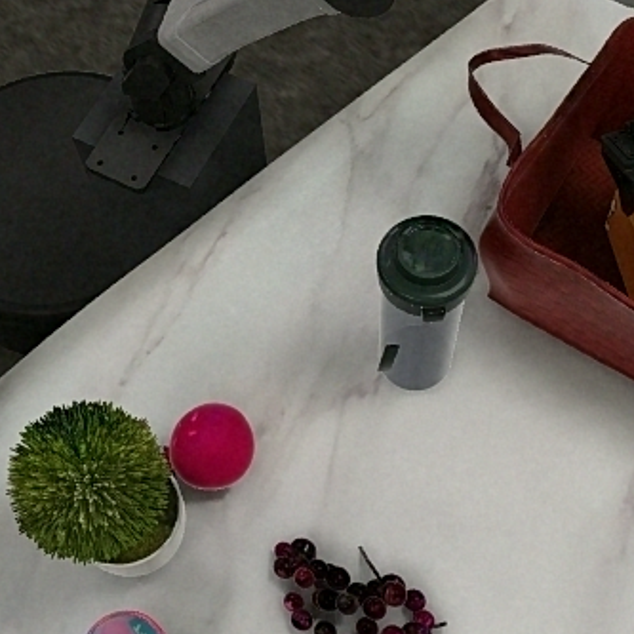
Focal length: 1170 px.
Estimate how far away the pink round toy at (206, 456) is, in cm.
99.9
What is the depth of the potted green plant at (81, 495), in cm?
84.4
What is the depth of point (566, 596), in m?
0.99
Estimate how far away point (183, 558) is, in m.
1.01
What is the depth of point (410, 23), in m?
2.13
